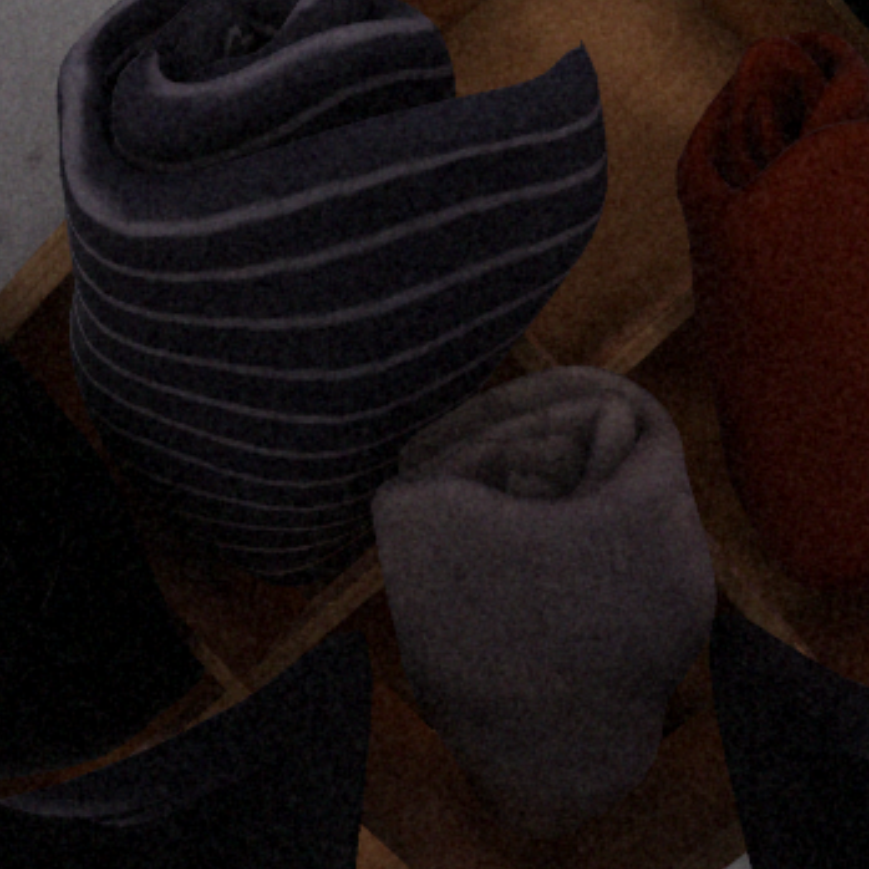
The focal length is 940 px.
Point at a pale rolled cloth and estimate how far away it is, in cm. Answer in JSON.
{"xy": [596, 596], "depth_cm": 12.1}
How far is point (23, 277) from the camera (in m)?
0.14
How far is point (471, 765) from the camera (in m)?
0.15
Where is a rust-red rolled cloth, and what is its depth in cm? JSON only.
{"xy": [800, 267], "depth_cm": 10.8}
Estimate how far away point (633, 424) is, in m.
0.13
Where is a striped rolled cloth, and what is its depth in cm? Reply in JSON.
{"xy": [242, 389], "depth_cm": 11.7}
